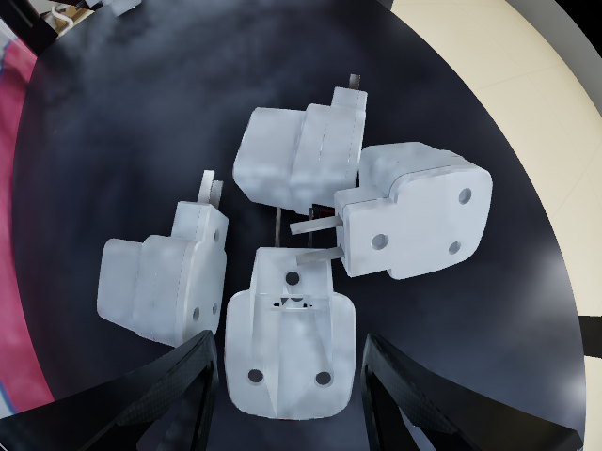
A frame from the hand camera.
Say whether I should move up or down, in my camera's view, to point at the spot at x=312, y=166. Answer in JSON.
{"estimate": "up"}

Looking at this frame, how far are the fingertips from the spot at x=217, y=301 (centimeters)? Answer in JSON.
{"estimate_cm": 4.5}

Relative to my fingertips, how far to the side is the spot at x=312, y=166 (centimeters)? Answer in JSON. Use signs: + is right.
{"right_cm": 1.0}

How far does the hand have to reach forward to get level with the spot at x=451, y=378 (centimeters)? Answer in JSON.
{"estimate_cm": 0.8}

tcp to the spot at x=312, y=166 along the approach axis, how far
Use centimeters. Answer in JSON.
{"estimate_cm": 2.4}

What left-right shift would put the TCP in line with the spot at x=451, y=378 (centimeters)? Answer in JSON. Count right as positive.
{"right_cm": 9.3}

